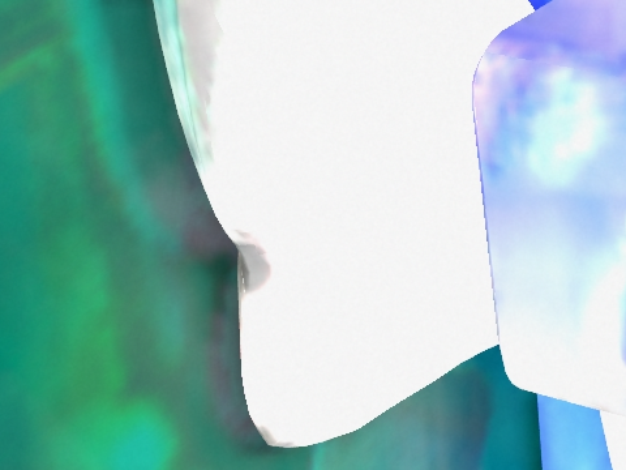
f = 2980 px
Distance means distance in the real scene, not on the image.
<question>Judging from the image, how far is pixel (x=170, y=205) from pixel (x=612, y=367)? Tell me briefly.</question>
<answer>The distance is about 16.7cm.</answer>
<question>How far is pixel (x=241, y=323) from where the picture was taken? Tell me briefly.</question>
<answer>The depth is 64.1cm.</answer>
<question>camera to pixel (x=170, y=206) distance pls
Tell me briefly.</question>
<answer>About 62.3cm.</answer>
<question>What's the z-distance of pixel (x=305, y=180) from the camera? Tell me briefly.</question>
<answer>Close to 61.8cm.</answer>
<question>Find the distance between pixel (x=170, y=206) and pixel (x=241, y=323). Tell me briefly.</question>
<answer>Just about 3.4cm.</answer>
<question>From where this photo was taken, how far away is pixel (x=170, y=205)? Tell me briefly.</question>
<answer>62.3cm, roughly.</answer>
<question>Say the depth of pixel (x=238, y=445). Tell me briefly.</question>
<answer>Pixel (x=238, y=445) sits about 65.8cm away.</answer>
